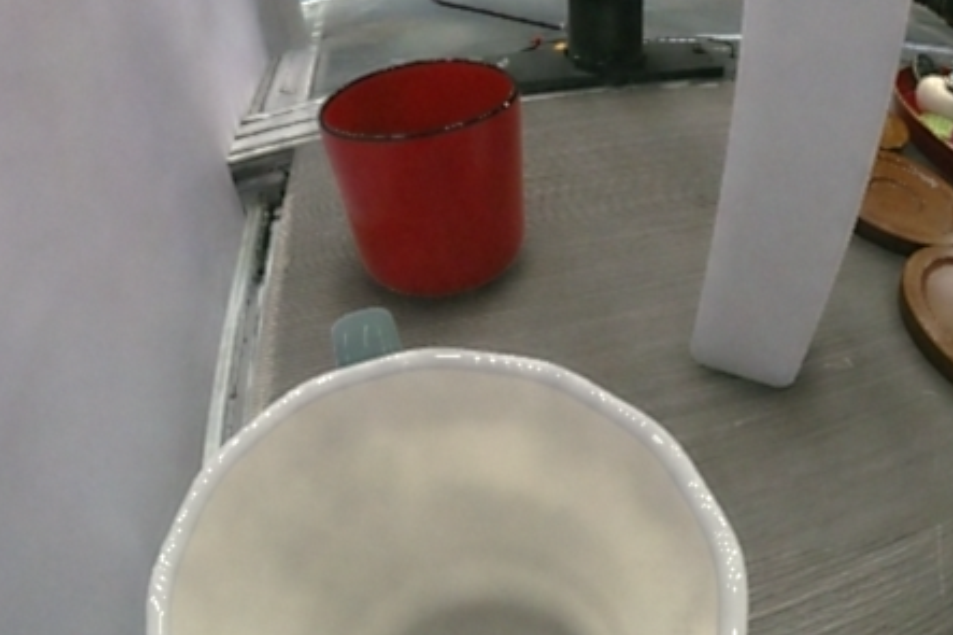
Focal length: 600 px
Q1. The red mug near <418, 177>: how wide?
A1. Just about 0.081 m.

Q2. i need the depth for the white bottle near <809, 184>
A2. Roughly 0.156 m from the viewpoint.

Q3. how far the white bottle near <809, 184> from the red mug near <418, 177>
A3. That's roughly 0.142 m.

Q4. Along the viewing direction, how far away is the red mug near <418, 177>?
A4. It's roughly 0.224 m from the lens.

